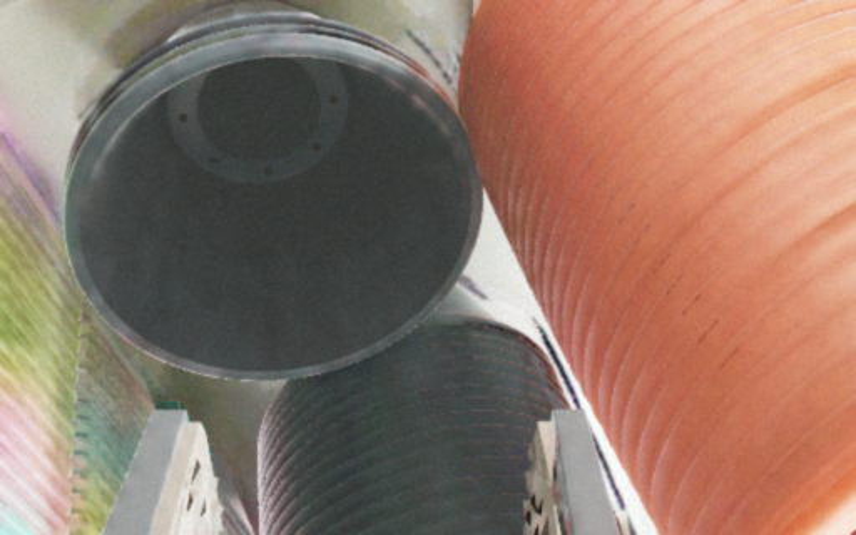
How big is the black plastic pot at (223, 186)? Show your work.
Actual size ≈ 29.6 cm
Edges: (63, 207), (483, 207)
Size in the image = 483 − 63 = 420 px
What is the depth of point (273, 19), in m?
0.592
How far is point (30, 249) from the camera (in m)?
0.725
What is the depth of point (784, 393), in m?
0.361
